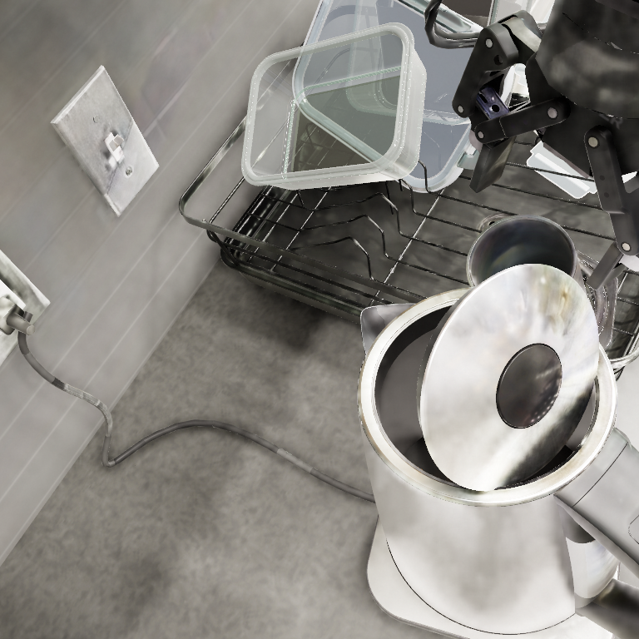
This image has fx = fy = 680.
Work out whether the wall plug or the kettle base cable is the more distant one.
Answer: The kettle base cable is the farther one.
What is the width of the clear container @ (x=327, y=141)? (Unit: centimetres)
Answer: Around 16.7 cm, I'd say.
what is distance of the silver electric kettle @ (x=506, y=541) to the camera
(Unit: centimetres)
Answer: Roughly 32.9 cm from the viewpoint.
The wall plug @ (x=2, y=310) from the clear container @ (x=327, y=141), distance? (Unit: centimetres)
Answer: My estimate is 34.6 cm.
